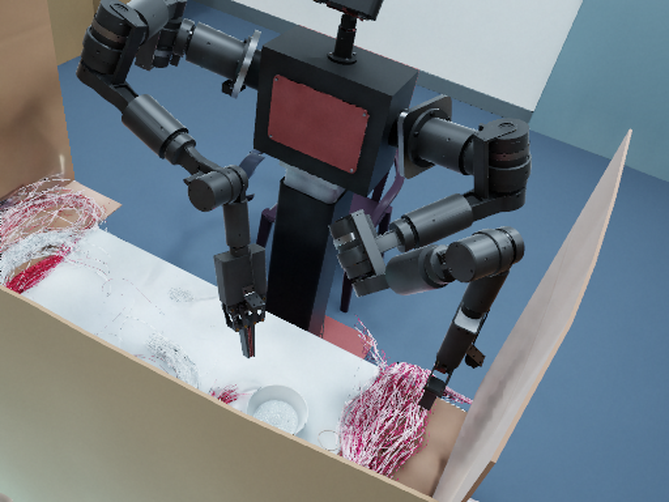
[request] How far away from the viewer does the surface at (319, 225) sit?
[reply] 4.9 feet
[request] How far into the scene is the surface at (309, 225), counting from the camera?
[reply] 4.9 feet
[request] From this vantage point, how far off is the surface at (587, 435)?
[reply] 6.6 feet
[request] Relative to the camera, is the surface at (169, 177) nearer than the surface at (4, 133)? Write 1 for yes and 0 for no.
[reply] 0
[request] Tell me how far into the scene the surface at (575, 371) sits, measured from the camera.
[reply] 7.2 feet
[request] Is the surface at (273, 177) more than 15 feet from where the picture was taken? Write 1 for yes and 0 for no.
[reply] 0
